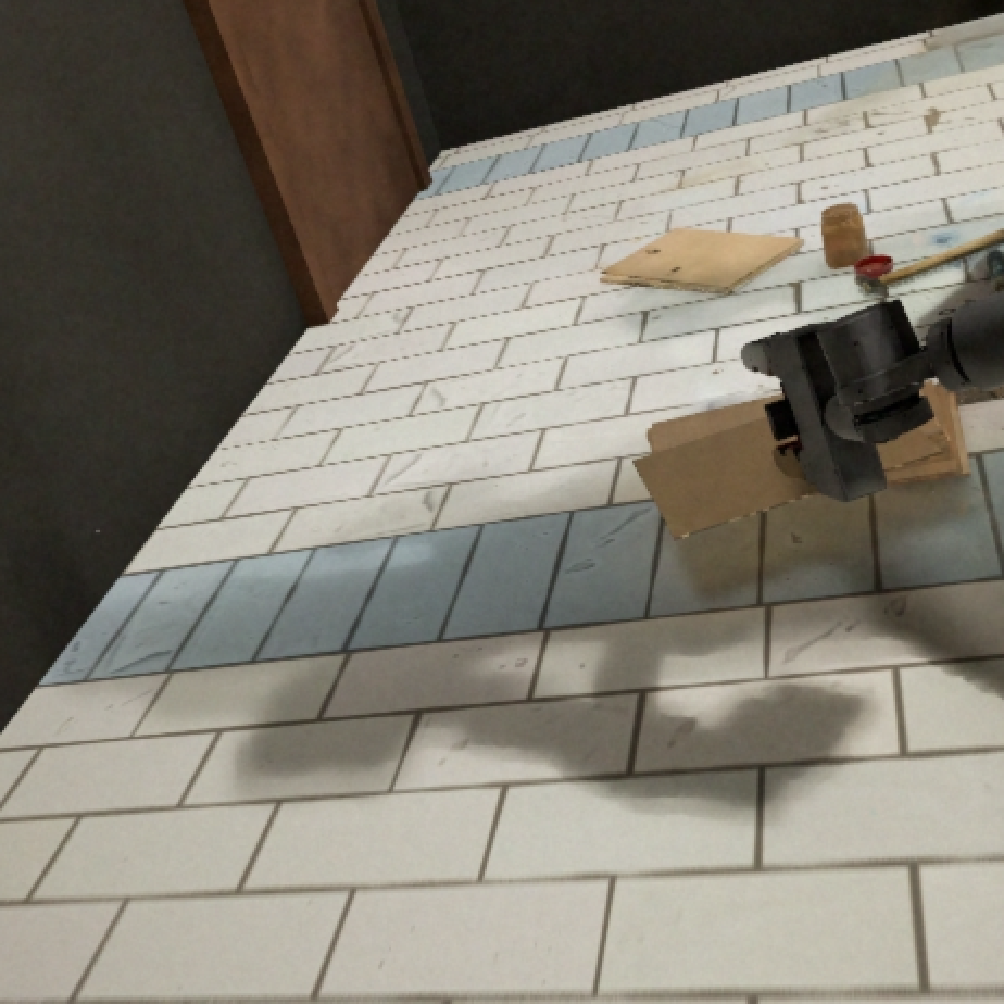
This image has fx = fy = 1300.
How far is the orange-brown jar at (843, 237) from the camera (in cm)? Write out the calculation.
True size ≈ 11.3 cm
Endpoints: (838, 204), (848, 266)
Size in pixels = √((848 − 838)² + (266 − 204)²) = 63 px
Distance = focal length × true size / size in pixels = 1300 × 11.3 / 63 = 233.2 cm
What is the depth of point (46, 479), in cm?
190.2
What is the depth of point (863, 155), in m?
2.709
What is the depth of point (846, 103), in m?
3.064
